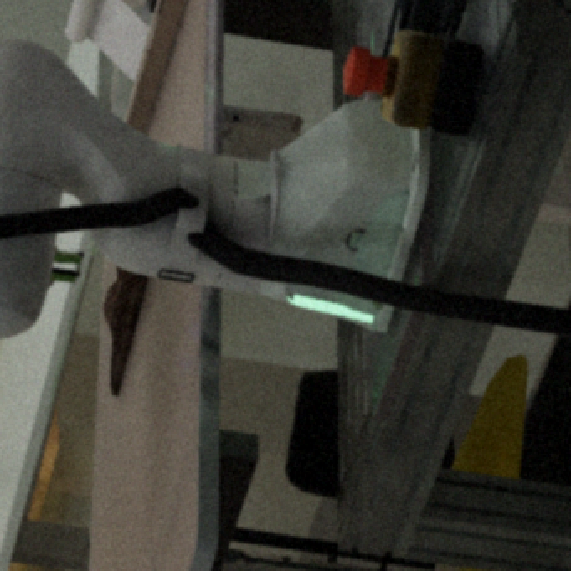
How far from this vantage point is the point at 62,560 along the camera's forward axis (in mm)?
4929

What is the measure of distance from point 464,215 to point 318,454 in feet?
8.03

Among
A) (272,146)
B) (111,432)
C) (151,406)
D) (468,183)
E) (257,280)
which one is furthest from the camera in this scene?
(272,146)

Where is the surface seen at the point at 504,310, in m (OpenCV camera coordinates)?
(0.175, 0.020, 2.558)

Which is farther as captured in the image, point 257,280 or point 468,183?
point 257,280

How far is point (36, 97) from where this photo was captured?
2640mm

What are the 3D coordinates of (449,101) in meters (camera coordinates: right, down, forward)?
(0.129, -0.145, 2.518)

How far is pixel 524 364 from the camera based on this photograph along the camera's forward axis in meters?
2.92

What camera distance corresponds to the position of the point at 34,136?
2.63 metres

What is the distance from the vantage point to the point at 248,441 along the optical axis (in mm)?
2819

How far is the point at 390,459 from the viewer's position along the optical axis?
2.75 m

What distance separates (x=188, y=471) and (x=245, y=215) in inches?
10.69

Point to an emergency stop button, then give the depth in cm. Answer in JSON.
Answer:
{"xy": [411, 91], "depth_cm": 251.3}

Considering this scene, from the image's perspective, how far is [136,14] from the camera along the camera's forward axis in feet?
11.56

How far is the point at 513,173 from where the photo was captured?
8.179 ft

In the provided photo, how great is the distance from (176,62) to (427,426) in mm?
748

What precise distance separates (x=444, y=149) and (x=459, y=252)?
0.375 ft

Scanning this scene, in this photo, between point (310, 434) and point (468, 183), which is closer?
point (468, 183)
